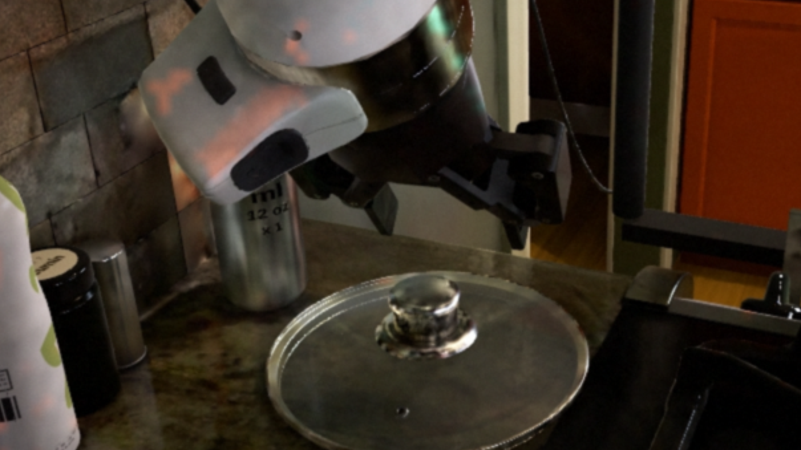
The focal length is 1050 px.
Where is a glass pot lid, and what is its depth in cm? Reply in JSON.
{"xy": [513, 381], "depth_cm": 58.7}
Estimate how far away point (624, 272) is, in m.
2.433
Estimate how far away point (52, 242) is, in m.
0.618
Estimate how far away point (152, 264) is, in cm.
70.6
